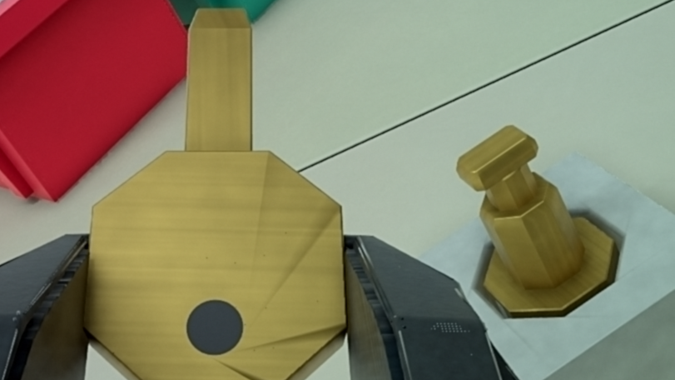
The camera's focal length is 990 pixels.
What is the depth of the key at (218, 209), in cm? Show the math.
True span ≈ 2.8 cm
Edge pixels: (91, 209), (341, 209)
Span in the image = 341 - 91 = 250 px
Depth = focal length × true span / span in the image = 990 × 2.8 / 250 = 11.1 cm
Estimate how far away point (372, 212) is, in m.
0.290
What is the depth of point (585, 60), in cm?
29.8
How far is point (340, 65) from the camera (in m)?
0.374
